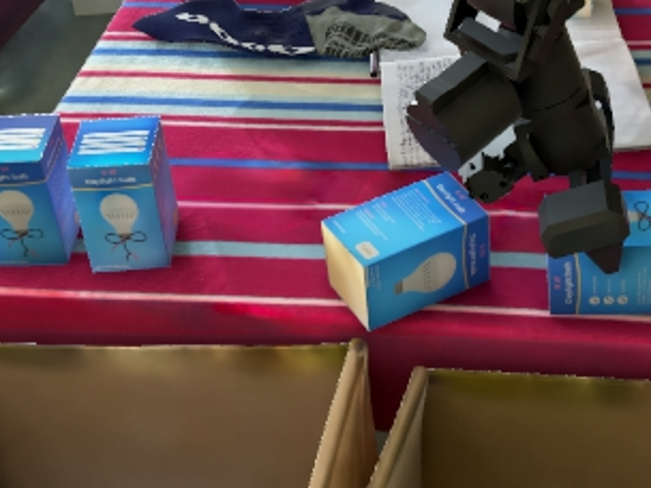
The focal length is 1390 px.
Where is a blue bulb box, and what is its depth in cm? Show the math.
Location: (414, 232)
Endpoints: (329, 282), (487, 215)
Size in pixels = sqrt((487 - 329)**2 + (282 - 215)**2) = 172 px
Actual size ~ 14.3 cm
Distance = focal length * actual size / size in pixels = 1390 * 14.3 / 172 = 115.6 cm
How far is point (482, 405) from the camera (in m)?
1.124
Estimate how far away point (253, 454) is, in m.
1.216
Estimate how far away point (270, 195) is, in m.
1.245
